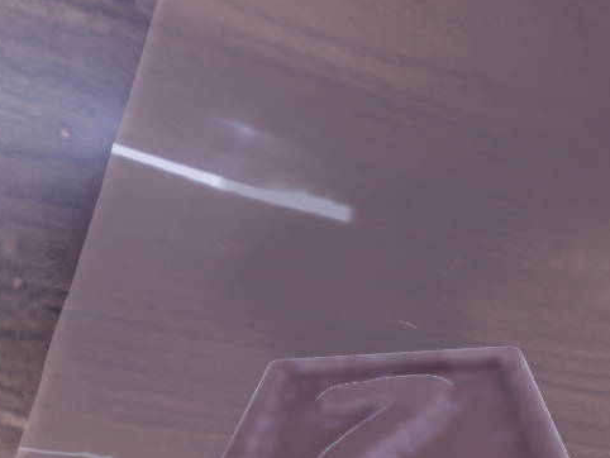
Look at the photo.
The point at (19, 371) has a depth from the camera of 16.2 centimeters.
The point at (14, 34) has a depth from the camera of 13.2 centimeters.
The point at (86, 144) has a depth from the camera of 14.0 centimeters.
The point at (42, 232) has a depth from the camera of 14.8 centimeters.
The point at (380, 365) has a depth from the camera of 9.1 centimeters.
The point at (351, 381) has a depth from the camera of 9.1 centimeters.
